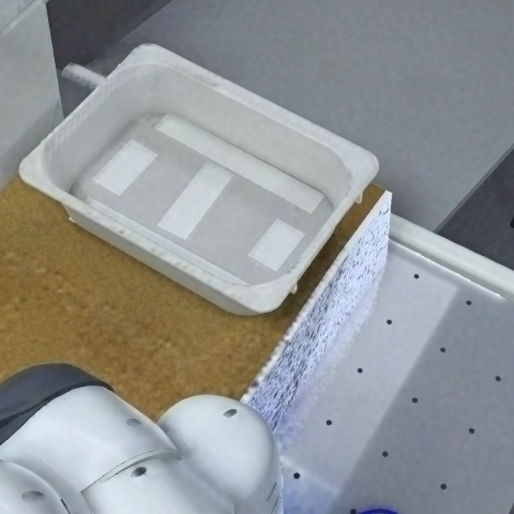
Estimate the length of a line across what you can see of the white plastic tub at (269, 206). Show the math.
Physical size ≈ 28.9 cm
Edge pixels: (144, 263), (244, 89)
Apparent size = √((244 - 144)² + (263 - 89)²) = 201 px
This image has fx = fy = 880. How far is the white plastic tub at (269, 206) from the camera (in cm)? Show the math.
Distance = focal length × physical size / apparent size = 880 × 28.9 / 201 = 126.5 cm
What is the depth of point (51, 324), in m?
1.179
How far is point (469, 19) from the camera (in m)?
1.776
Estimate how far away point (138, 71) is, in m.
1.301
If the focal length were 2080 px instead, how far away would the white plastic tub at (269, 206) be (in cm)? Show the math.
Distance = focal length × physical size / apparent size = 2080 × 28.9 / 201 = 299.1 cm
